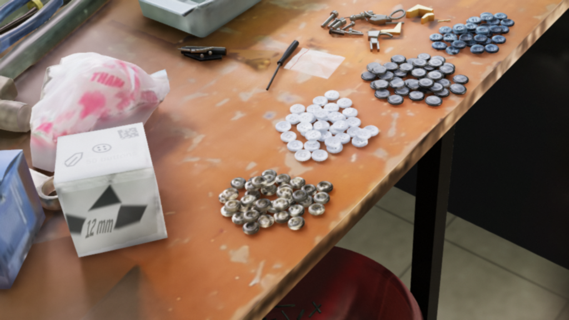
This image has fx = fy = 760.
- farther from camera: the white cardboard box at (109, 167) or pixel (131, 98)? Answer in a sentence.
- Between pixel (131, 98) and the white cardboard box at (109, 167), the one that lies farther from the camera is pixel (131, 98).
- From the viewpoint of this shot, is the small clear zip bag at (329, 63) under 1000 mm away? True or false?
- true
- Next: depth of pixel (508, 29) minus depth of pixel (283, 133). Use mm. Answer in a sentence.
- Depth-wise, pixel (508, 29) exceeds pixel (283, 133) by 113 mm.
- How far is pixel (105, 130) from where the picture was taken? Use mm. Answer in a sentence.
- The distance between the lens and pixel (105, 130) is 606 mm.
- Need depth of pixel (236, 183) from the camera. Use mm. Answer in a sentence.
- The camera sees pixel (236, 183) at a depth of 648 mm.
